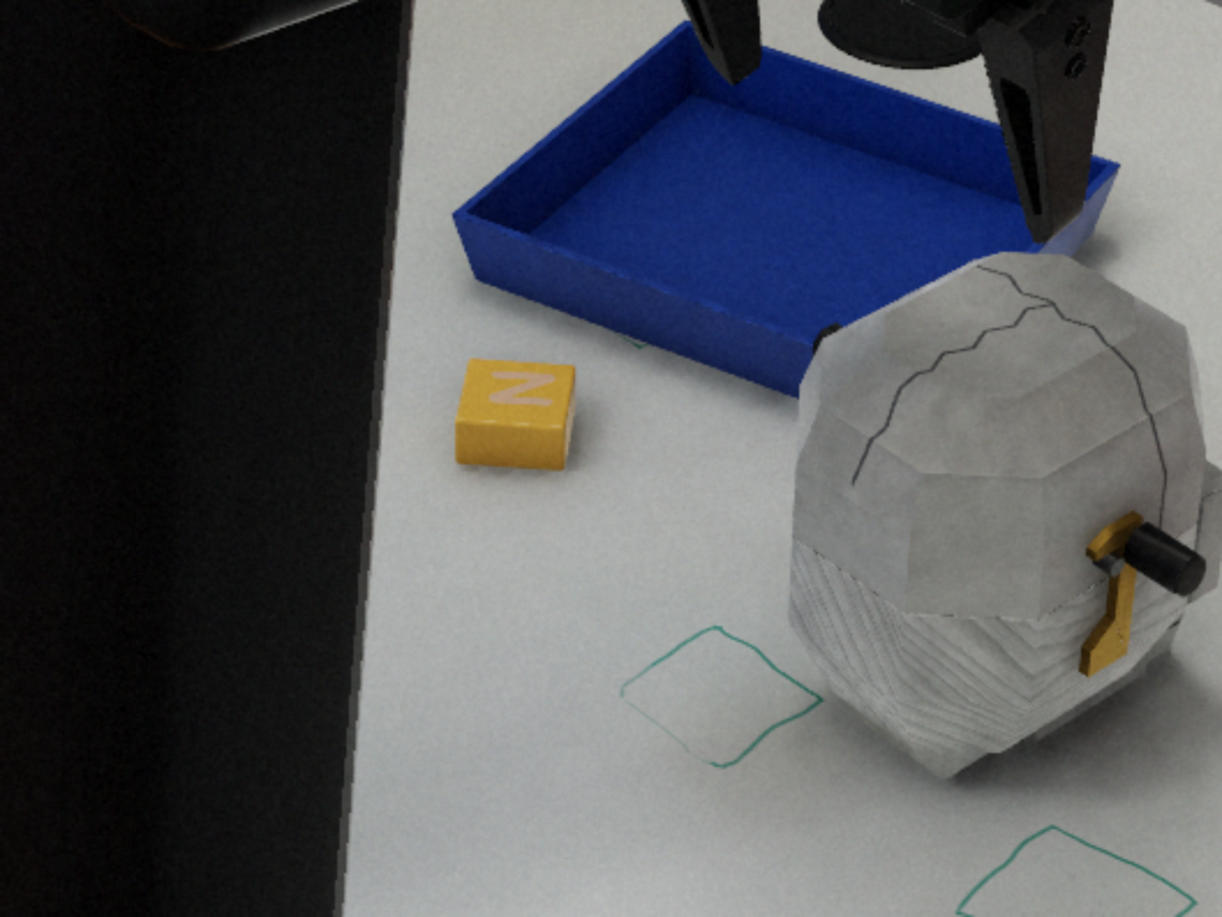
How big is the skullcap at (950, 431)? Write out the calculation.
Actual size ≈ 9.8 cm
Edge pixels: (797, 424), (1205, 445)
Apparent size = √((1205 − 797)² + (445 − 424)²) = 409 px
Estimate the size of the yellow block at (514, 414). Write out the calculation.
Actual size ≈ 3.1 cm
Edge pixels: (457, 410), (572, 418)
Apparent size = √((572 − 457)² + (418 − 410)²) = 115 px
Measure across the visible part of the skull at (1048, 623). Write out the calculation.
Actual size ≈ 10.1 cm
Edge pixels: (815, 667), (1203, 595)
Apparent size = √((1203 − 815)² + (667 − 595)²) = 395 px
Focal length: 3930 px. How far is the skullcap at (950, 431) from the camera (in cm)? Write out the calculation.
Depth = focal length × actual size / apparent size = 3930 × 9.8 / 409 = 94.2 cm
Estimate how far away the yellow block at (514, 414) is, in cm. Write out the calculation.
Depth = focal length × actual size / apparent size = 3930 × 3.1 / 115 = 105.9 cm
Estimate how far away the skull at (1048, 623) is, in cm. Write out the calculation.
Depth = focal length × actual size / apparent size = 3930 × 10.1 / 395 = 100.5 cm
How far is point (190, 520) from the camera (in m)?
0.394
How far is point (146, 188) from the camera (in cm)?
37.2
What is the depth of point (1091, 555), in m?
0.916
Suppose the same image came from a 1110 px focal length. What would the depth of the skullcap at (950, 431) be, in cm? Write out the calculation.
Depth = focal length × actual size / apparent size = 1110 × 9.8 / 409 = 26.6 cm
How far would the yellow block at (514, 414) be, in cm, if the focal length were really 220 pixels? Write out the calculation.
Depth = focal length × actual size / apparent size = 220 × 3.1 / 115 = 5.9 cm
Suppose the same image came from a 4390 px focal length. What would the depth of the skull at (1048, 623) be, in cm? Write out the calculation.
Depth = focal length × actual size / apparent size = 4390 × 10.1 / 395 = 112.3 cm
